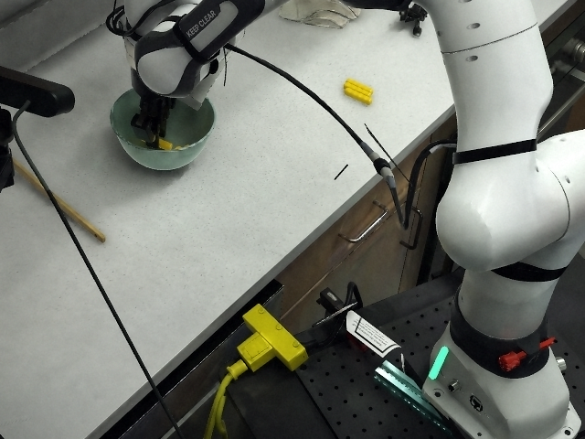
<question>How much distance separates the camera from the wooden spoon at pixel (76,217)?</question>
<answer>5.5 ft</answer>
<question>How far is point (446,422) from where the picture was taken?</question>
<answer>4.8 ft</answer>
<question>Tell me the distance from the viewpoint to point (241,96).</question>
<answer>6.3 ft</answer>
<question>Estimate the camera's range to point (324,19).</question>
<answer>6.9 ft</answer>
